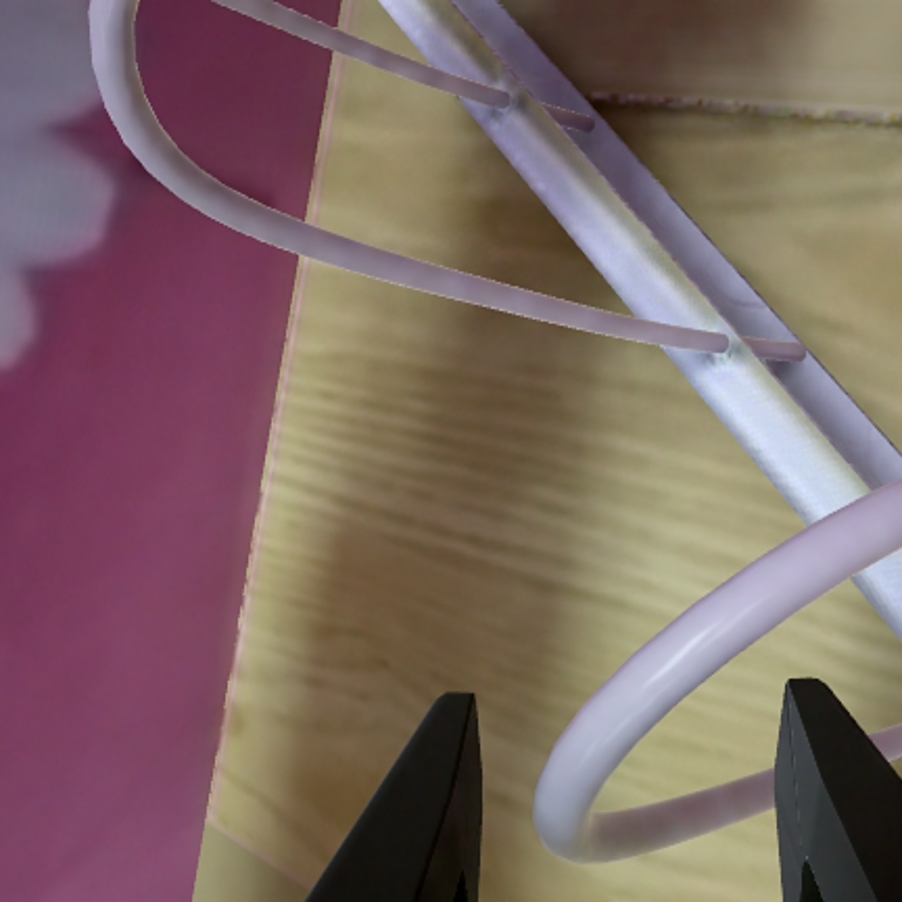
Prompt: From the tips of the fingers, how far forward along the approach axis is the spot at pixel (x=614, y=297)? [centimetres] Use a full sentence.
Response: The axial distance from the jaws to the spot at pixel (x=614, y=297) is 22 centimetres.

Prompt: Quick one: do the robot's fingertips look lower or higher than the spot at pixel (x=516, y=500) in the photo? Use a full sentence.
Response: The robot's fingertips are lower in the photo.

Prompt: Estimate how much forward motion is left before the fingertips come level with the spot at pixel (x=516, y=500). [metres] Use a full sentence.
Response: The axial distance from the jaws to the spot at pixel (x=516, y=500) is 0.20 metres.

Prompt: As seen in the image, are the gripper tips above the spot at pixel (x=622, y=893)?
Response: Yes.

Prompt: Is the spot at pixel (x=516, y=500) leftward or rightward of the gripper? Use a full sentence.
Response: With the gripper as reference, the spot at pixel (x=516, y=500) sits to the left.

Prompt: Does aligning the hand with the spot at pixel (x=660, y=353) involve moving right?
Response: yes

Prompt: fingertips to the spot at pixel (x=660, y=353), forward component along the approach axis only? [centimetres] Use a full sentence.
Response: The forward offset of the spot at pixel (x=660, y=353) from the gripper's fingertips along the approach axis is 20 centimetres.

